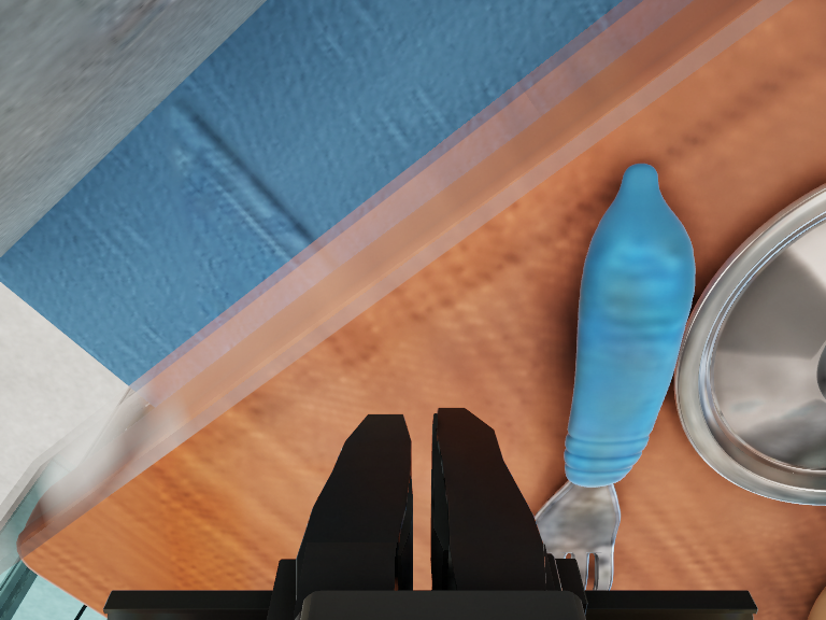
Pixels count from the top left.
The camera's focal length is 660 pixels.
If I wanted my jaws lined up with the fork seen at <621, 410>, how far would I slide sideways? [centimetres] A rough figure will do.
right 5cm
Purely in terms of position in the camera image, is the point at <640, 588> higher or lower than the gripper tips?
lower
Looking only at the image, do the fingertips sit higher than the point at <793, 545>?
yes
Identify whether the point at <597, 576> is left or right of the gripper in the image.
right
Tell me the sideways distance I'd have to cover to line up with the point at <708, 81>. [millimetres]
right 57mm
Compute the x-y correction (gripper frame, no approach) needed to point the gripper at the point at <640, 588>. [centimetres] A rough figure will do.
right 7cm; down 8cm
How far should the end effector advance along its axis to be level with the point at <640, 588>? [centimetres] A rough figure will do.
approximately 3cm
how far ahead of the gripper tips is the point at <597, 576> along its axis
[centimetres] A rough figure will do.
approximately 3cm
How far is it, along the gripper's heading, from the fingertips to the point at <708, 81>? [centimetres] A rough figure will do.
approximately 3cm
